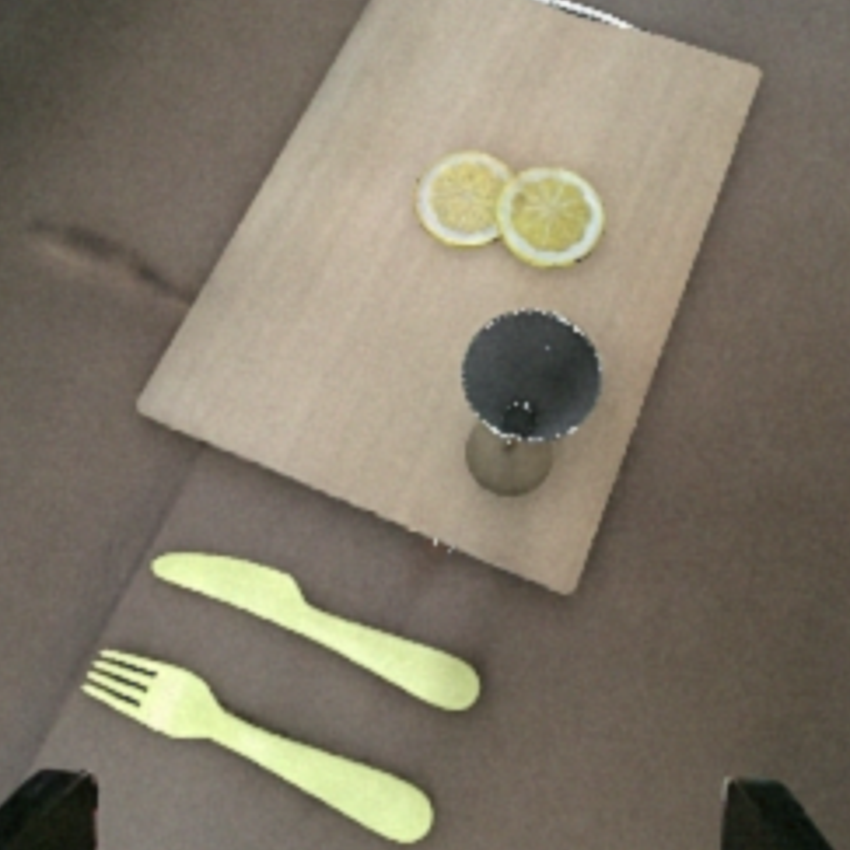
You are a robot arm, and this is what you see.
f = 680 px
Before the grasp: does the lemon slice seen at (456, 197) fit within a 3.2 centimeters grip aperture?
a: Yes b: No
b
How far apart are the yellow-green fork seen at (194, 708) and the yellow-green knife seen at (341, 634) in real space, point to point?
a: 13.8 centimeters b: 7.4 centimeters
b
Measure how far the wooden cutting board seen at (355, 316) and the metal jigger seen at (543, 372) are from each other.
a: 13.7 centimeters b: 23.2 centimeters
a
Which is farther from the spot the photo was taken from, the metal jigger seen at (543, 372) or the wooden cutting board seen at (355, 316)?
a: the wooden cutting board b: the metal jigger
a
